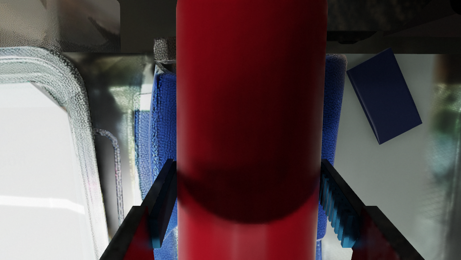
Tell me how much farther the gripper must advance to line up with the dark blue block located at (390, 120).
[a] 61mm [b] 118mm
[a]
Which way to the dark blue block from the tool tip, left or right?
[a] right [b] left
[a]
In the wrist image, what vertical offset does the dark blue block have from the end effector's pointing axis? In millimeters, please.
up by 10mm
